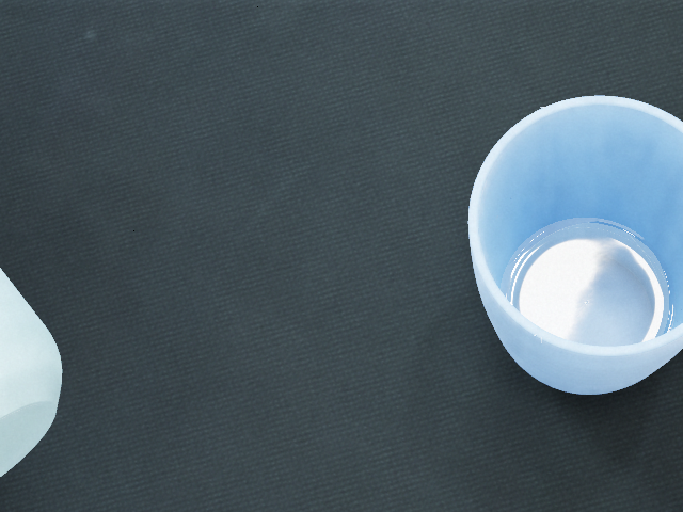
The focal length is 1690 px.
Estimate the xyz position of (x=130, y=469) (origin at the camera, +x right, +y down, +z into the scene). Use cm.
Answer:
(-7.2, 7.4, 58.1)

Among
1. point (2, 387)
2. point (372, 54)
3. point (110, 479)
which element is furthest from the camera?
point (372, 54)

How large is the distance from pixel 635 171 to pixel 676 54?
0.315 feet

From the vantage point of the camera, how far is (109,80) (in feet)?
2.052

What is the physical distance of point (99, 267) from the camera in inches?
23.77

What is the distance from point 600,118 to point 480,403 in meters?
0.122

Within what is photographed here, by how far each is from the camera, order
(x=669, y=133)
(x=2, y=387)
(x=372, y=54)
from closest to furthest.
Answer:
(x=2, y=387) < (x=669, y=133) < (x=372, y=54)

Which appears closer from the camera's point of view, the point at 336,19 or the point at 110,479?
the point at 110,479

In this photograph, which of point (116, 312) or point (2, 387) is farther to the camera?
point (116, 312)

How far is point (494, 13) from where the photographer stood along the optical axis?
62.1 cm

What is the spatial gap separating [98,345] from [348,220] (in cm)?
9.9

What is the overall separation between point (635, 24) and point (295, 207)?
14.1 cm

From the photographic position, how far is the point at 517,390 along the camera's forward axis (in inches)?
22.76

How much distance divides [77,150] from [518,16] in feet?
0.554

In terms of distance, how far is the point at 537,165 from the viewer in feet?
1.725

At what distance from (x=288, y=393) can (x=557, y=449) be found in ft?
0.308

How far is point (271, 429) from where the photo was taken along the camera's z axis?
1.906 ft

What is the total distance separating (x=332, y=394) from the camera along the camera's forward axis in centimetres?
58.3

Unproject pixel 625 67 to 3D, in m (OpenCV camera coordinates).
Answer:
(0.103, -0.068, 0.611)

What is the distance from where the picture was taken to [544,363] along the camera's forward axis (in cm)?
50.2

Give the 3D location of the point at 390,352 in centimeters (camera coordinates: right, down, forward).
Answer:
(1.7, 3.3, 58.6)

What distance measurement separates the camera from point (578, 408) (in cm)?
57.5
